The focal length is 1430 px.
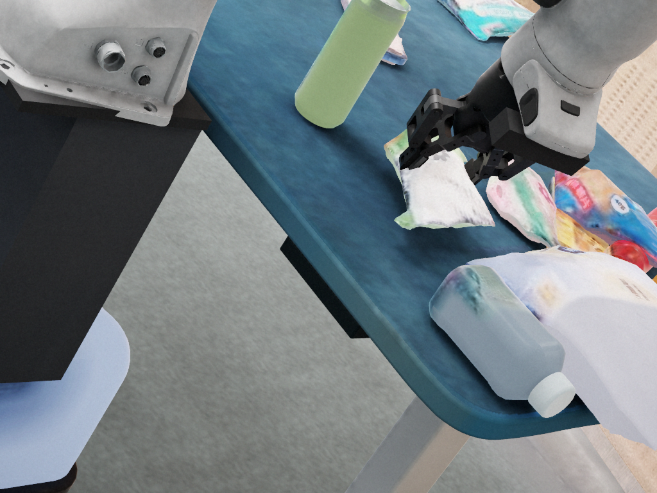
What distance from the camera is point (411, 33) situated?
1.81 meters

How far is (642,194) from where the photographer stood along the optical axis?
177.5 centimetres

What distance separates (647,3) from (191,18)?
387 millimetres

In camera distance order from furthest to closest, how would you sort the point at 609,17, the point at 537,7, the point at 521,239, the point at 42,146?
1. the point at 537,7
2. the point at 521,239
3. the point at 42,146
4. the point at 609,17

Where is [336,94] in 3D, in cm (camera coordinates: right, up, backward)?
(0.8, 15.1, -142.4)

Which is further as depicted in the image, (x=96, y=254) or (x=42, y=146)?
(x=96, y=254)

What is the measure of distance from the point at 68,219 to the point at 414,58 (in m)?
0.58

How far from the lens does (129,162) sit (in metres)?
1.32

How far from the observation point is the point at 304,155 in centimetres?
138.0

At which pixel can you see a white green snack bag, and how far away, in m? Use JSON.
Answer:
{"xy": [457, 200], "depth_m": 1.356}

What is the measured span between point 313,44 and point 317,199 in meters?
0.34

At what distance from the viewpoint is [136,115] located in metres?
1.25

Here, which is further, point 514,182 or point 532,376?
point 514,182

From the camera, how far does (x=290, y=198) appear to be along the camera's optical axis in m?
1.30

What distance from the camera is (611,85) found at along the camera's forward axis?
9.045 ft

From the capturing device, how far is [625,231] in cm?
150.7

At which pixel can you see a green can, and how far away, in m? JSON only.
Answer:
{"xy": [320, 91], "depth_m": 1.426}

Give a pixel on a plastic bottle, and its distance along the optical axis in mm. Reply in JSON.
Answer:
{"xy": [464, 292], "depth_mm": 1216}

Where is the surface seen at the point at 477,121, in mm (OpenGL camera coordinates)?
(136, 115, -1316)

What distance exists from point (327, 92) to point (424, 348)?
1.091ft
